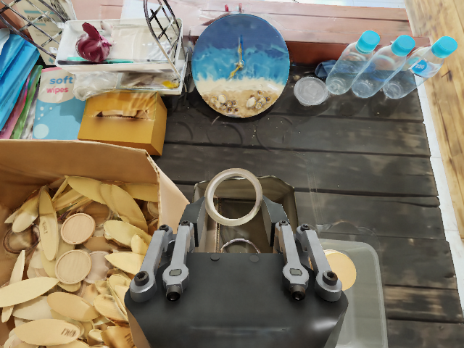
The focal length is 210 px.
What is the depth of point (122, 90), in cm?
41.1
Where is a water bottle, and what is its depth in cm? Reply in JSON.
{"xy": [397, 52], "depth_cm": 35.9}
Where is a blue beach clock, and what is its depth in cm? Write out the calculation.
Pixel: (240, 72)
Opposite edges: (240, 13), (240, 118)
Size in the image = 118 - 13 = 105 px
Actual size ≈ 20.5 cm
Depth = focal length × actual size / size in the image = 210 × 20.5 / 105 = 41.0 cm
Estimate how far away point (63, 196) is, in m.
0.346
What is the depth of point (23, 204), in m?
0.325
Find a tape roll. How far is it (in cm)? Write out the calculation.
Pixel: (214, 214)
Opposite edges: (233, 168), (233, 226)
Size in the image = 226 - 168 = 58 px
Actual size ≈ 5.1 cm
Depth = focal length × actual size / size in the image = 210 × 5.1 / 58 = 18.5 cm
